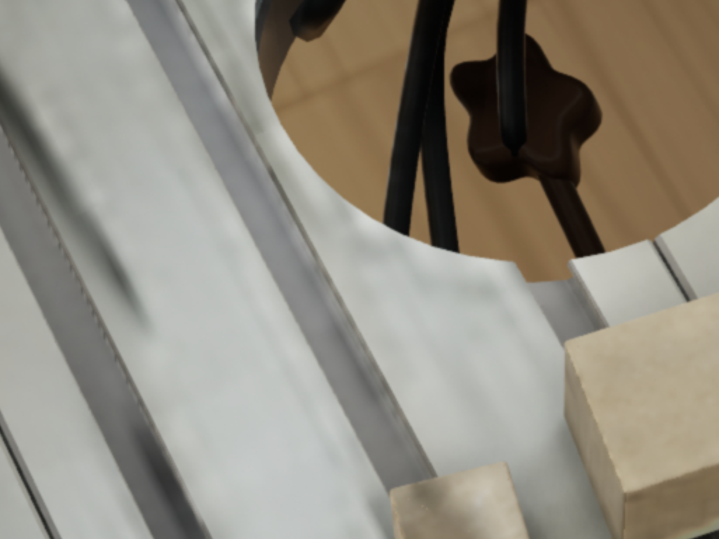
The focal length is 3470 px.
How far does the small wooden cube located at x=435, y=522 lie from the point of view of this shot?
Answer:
About 0.578 metres
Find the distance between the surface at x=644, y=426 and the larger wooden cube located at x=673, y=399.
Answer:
About 0.007 metres
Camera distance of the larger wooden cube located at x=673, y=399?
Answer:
About 0.576 metres
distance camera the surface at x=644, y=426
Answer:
About 0.574 metres
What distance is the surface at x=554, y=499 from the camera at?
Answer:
About 0.602 metres
